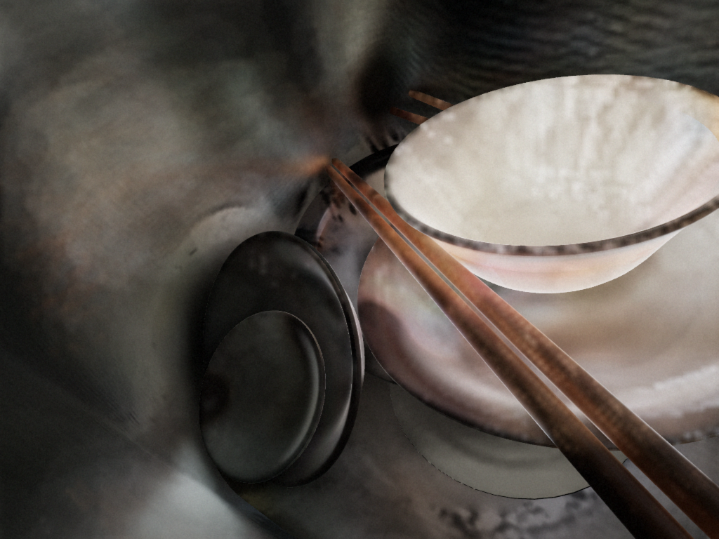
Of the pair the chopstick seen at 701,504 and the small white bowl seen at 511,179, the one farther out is the small white bowl.
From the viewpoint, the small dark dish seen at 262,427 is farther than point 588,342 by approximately 0.027 m.
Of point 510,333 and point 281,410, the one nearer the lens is point 510,333.
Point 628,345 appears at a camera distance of 0.150 m.
